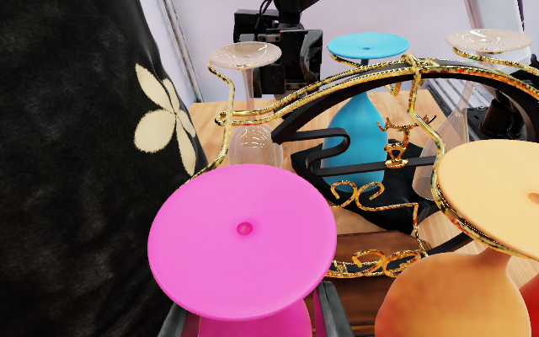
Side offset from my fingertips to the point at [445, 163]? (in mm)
86 mm to the right
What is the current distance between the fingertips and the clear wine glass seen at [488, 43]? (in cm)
32.4 cm
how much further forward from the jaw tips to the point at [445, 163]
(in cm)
4.3 cm
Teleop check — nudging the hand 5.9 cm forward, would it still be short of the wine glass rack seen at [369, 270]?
Yes
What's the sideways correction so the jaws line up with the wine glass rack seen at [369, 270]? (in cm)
10.0 cm to the right
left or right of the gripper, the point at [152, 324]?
Left
